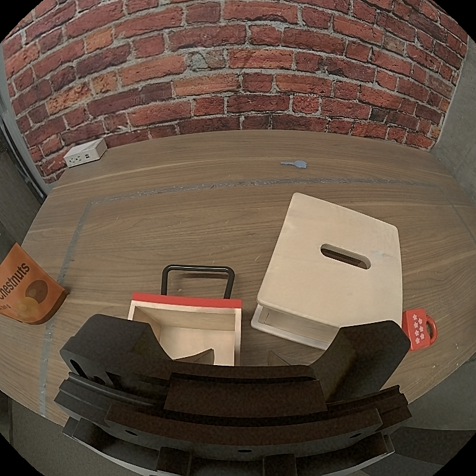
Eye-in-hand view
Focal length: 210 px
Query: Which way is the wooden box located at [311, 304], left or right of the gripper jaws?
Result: right
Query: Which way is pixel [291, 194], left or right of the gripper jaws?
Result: right
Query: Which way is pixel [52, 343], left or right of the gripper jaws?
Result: left
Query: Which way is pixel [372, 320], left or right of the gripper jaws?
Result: right
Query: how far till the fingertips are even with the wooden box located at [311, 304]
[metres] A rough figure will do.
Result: 0.04 m
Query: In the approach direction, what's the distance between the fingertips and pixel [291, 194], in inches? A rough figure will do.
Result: 13 in
